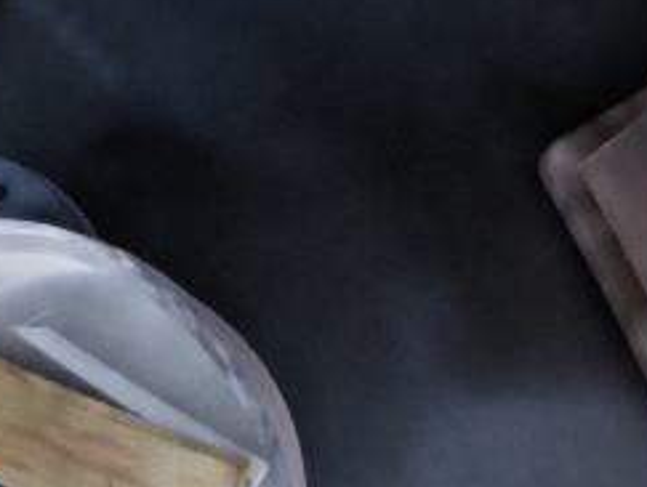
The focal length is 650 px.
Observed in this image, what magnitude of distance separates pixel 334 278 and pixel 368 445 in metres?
0.043

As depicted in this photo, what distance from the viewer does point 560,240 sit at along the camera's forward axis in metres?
0.158

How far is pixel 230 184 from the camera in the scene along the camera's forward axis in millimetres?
167

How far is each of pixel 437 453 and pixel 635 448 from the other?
0.052 meters

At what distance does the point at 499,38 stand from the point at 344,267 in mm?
74

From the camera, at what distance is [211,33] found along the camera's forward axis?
0.172 meters

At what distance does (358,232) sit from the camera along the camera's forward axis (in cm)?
16.2

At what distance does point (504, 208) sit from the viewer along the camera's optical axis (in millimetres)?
160

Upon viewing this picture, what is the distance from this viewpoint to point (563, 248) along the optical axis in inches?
6.19

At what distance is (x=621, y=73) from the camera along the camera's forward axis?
16.1cm

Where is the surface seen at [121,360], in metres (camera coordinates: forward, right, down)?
(0.161, -0.052, 0.031)

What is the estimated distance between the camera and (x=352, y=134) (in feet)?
0.542

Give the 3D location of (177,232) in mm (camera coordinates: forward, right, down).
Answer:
(167, -38, -3)

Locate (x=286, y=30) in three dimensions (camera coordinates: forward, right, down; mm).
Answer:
(170, -10, -58)

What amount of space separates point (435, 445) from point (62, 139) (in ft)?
0.428

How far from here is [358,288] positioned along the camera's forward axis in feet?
0.528

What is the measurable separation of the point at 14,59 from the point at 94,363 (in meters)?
0.096
